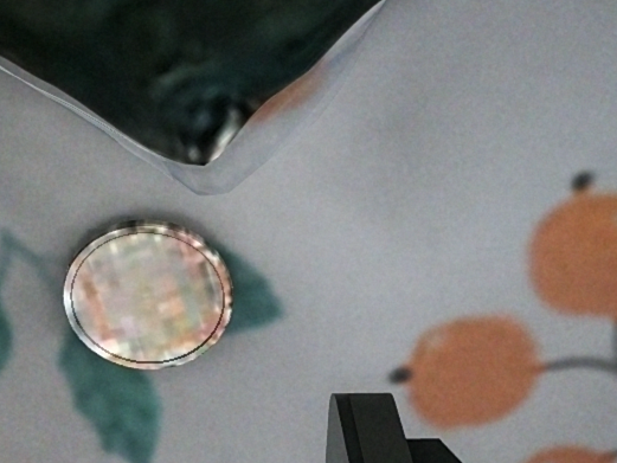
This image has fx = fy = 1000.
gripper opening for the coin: 1.0 inches
